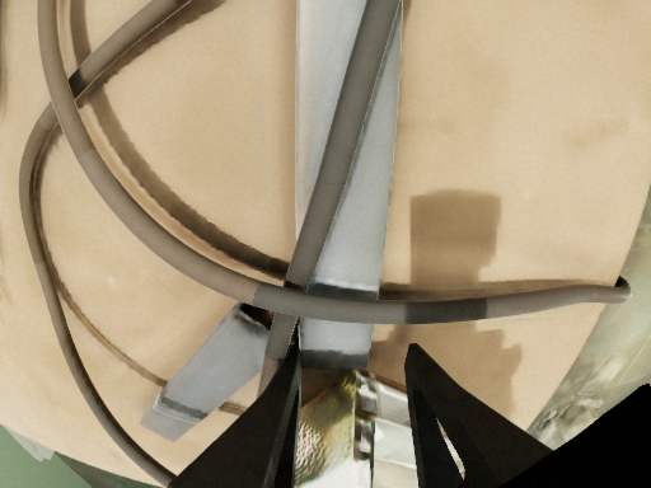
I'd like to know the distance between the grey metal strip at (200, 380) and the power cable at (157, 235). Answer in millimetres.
77
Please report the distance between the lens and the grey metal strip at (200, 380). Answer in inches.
4.9
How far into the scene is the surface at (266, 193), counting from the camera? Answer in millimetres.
99
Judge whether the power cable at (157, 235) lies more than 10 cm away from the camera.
No
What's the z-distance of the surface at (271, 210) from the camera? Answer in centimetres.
10.1
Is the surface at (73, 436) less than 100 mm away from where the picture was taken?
No
